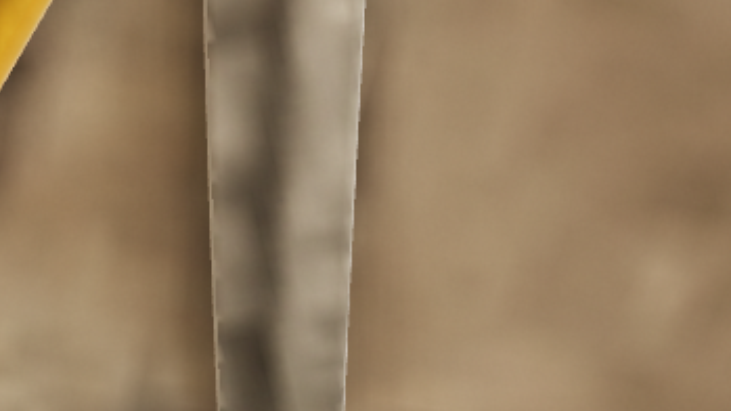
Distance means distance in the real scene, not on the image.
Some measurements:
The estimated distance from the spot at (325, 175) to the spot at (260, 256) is 1 cm.
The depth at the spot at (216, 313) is 11 cm.
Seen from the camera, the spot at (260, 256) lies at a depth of 11 cm.
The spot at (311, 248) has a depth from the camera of 11 cm.
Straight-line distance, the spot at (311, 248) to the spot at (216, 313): 1 cm.
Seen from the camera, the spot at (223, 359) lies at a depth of 11 cm.
